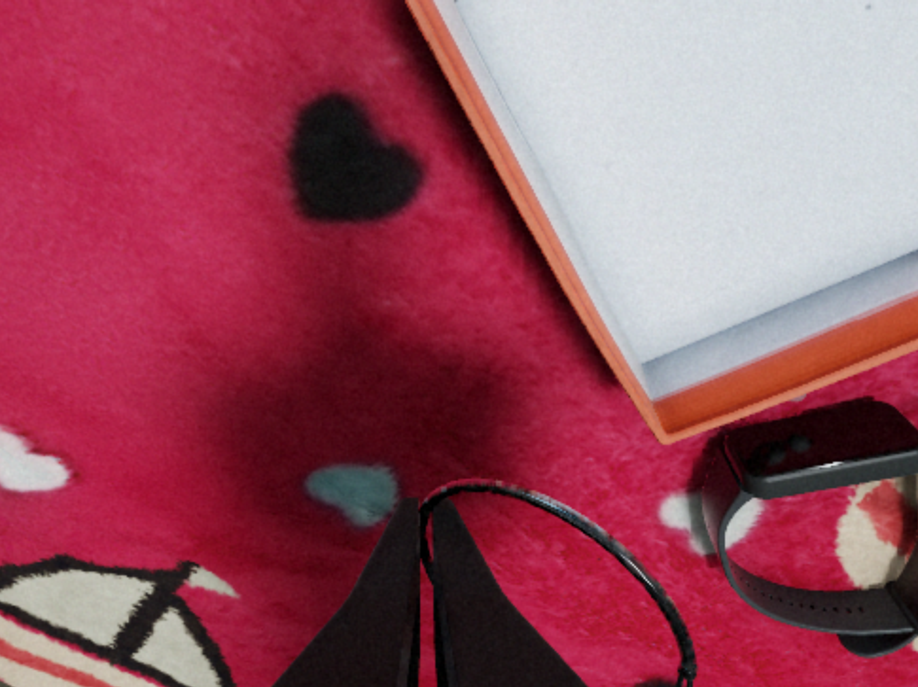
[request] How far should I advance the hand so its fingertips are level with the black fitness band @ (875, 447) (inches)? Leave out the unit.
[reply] 1.4
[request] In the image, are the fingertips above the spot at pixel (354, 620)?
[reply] yes
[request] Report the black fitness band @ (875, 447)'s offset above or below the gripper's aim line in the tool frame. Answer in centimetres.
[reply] down: 1.3
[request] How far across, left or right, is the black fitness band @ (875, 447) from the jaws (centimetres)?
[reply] right: 11.5
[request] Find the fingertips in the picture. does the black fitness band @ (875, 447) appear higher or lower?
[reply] higher
